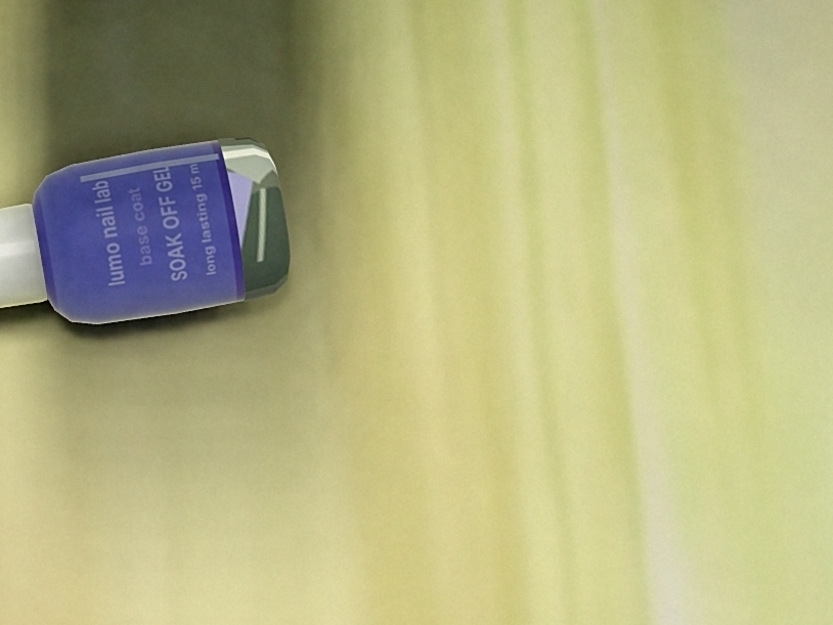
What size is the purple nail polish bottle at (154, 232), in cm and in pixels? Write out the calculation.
Real size ≈ 4.3 cm
Opposite edges: (40, 252), (285, 210)
Apparent size = √((285 - 40)² + (252 - 210)²) = 249 px
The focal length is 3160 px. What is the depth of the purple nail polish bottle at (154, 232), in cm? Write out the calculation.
Depth = focal length × real size / apparent size = 3160 × 4.3 / 249 = 54.6 cm
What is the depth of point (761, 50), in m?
0.585
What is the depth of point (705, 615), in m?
0.560
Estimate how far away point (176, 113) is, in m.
0.576
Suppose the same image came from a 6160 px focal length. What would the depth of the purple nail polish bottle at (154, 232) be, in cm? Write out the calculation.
Depth = focal length × real size / apparent size = 6160 × 4.3 / 249 = 106.4 cm
